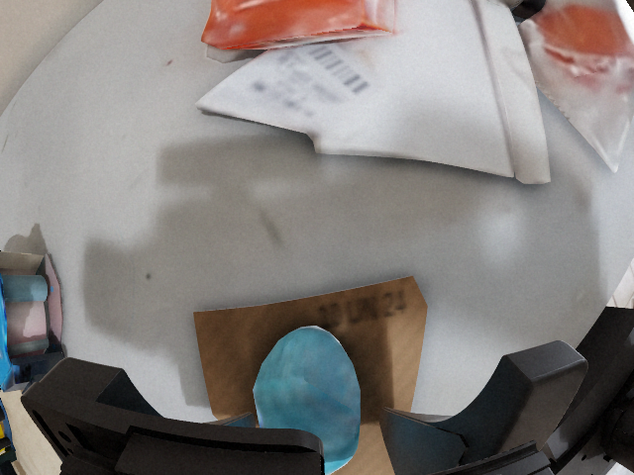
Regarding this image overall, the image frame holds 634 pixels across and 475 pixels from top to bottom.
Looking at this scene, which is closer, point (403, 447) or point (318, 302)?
point (403, 447)

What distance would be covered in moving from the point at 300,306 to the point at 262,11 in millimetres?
175

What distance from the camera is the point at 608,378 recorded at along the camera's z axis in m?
0.129

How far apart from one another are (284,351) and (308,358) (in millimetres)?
13

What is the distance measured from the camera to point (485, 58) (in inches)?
6.27

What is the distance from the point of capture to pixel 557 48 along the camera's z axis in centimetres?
13.0

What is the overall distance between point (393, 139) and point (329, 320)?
0.353 feet

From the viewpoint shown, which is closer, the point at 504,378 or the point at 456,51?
the point at 504,378

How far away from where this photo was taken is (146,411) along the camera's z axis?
0.051 m

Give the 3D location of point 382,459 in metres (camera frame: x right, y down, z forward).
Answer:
(0.040, 0.135, 0.140)

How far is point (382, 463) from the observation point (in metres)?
0.139

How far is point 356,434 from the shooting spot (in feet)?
0.389

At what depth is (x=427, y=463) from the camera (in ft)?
0.241

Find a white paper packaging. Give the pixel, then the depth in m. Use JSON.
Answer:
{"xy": [456, 104], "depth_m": 0.158}

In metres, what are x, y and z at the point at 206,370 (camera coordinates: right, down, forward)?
(-0.065, 0.078, 0.152)

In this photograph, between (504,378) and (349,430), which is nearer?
(504,378)

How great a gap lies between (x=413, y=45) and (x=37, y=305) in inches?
13.25

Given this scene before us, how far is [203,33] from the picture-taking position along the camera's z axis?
149mm
